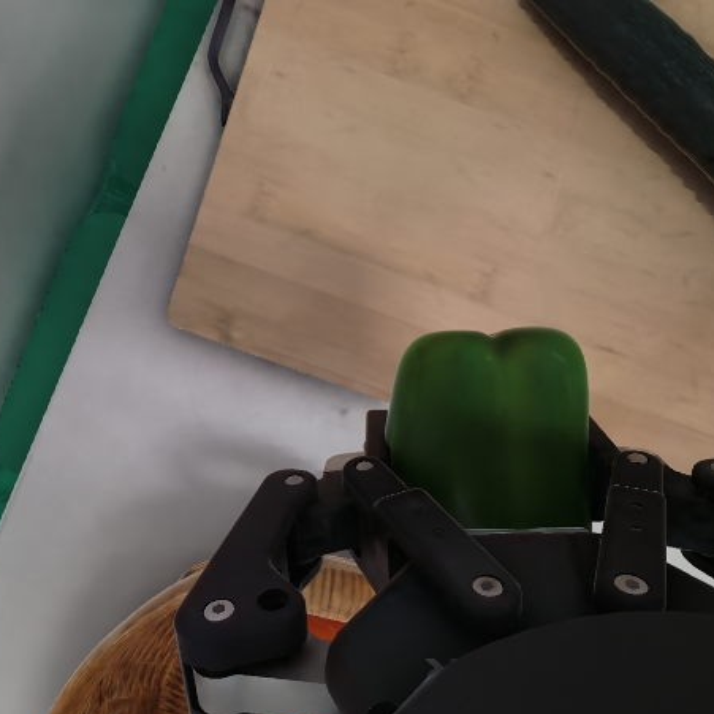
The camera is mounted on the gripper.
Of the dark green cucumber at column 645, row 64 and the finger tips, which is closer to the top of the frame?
the dark green cucumber at column 645, row 64
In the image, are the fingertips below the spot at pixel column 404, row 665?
no
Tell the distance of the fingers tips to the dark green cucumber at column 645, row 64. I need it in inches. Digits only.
8.1
